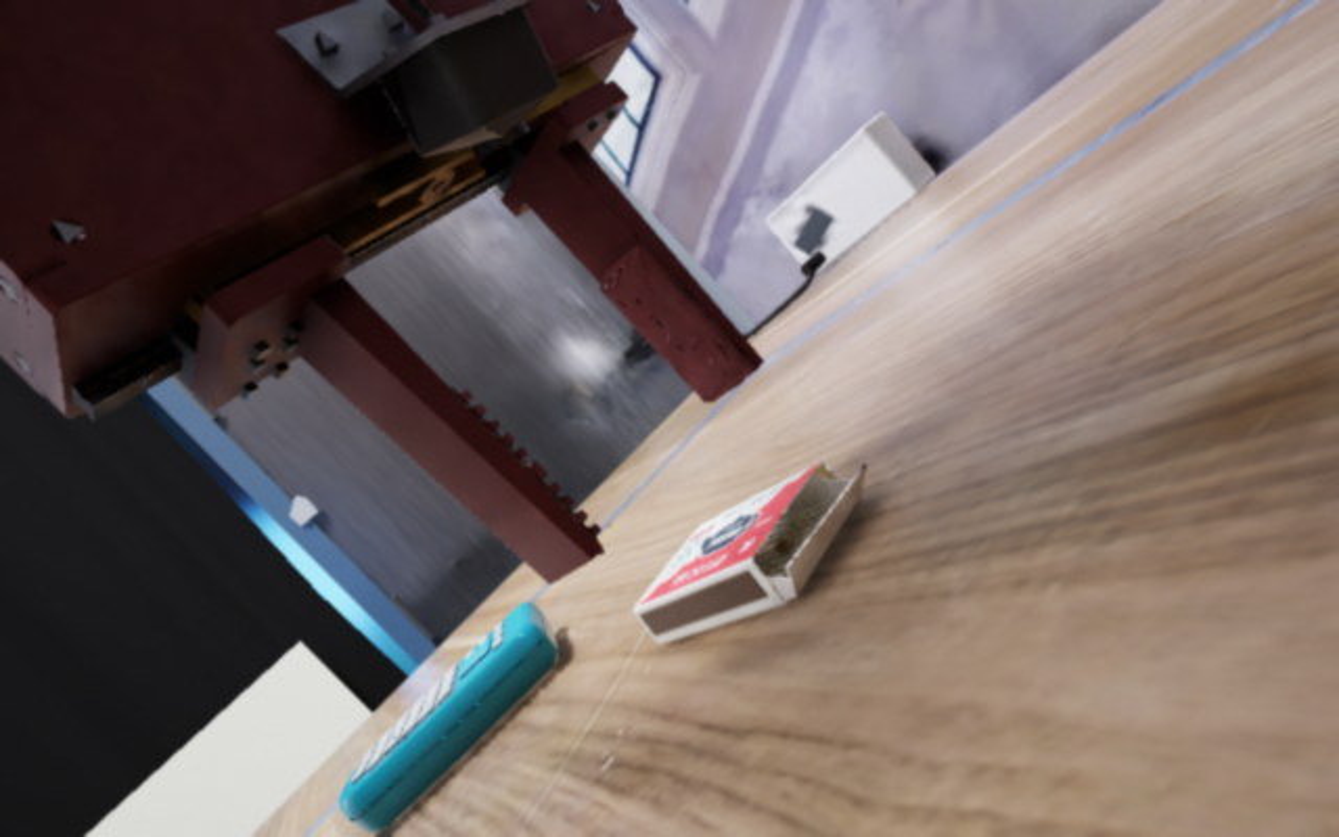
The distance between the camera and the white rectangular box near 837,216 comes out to 0.73 metres.
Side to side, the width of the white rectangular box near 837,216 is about 0.07 metres.
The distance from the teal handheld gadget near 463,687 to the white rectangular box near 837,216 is 0.57 metres.
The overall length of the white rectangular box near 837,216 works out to 0.14 metres.
